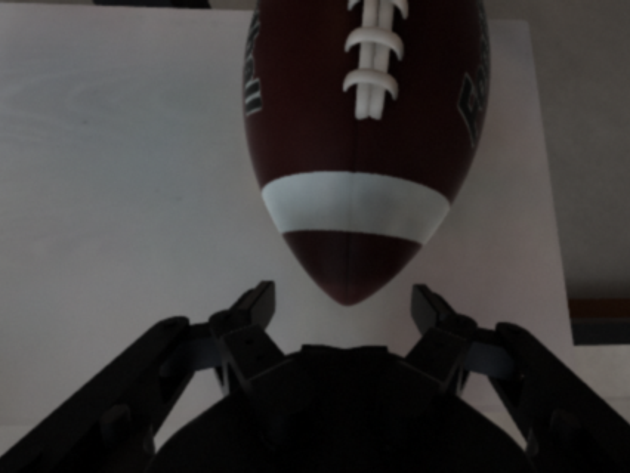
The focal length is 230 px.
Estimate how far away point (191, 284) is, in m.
0.209
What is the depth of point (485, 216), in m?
0.228
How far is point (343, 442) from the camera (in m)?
0.051
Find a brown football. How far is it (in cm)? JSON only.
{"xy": [360, 92], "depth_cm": 8.3}
